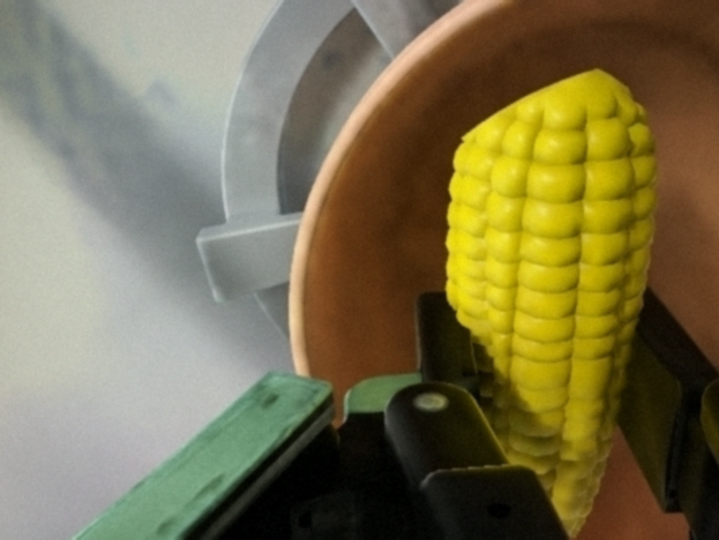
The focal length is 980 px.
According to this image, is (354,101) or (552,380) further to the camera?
(354,101)

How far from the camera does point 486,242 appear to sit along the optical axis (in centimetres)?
14.4

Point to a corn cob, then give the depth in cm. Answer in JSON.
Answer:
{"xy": [568, 334], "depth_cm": 14.5}

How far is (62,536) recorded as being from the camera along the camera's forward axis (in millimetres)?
280

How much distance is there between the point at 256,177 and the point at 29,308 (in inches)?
2.91

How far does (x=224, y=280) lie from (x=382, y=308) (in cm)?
3.9

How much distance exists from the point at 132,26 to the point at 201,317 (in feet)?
0.246

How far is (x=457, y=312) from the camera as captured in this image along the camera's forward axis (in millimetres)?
155

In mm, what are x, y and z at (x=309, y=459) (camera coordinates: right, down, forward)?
(-6, 22, 115)

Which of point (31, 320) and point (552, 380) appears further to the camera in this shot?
point (31, 320)

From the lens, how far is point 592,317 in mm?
145

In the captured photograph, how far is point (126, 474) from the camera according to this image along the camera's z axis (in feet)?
0.891

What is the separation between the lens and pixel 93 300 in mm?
252

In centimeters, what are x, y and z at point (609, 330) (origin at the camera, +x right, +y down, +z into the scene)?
(3.7, 0.9, 14.6)

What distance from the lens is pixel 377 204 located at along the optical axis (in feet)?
0.656

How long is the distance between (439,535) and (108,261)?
0.169 m

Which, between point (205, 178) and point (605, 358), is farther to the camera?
point (205, 178)

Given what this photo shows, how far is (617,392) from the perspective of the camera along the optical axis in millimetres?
157
